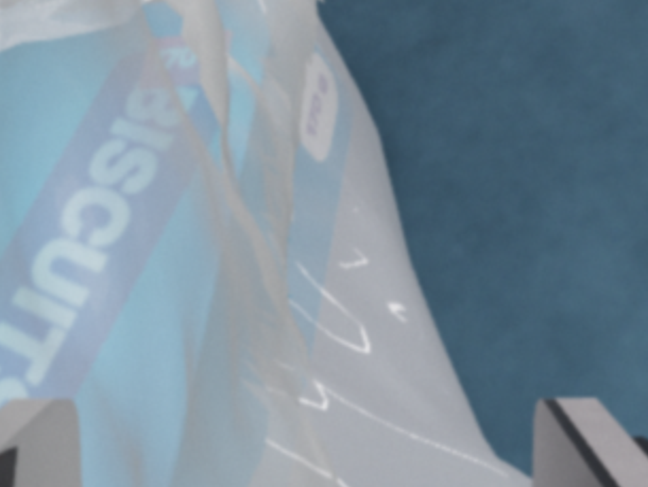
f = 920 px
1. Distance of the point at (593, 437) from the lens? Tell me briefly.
9.7 centimeters or so.
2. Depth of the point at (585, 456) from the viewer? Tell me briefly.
9.1 centimeters, roughly.
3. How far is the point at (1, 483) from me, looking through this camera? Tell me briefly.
Depth: 9.2 centimeters.
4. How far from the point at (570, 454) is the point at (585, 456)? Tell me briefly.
About 0.5 centimeters, straight-line.
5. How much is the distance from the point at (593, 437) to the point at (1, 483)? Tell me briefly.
My estimate is 6.1 centimeters.
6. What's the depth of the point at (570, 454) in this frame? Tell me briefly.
About 9.6 centimeters from the camera.
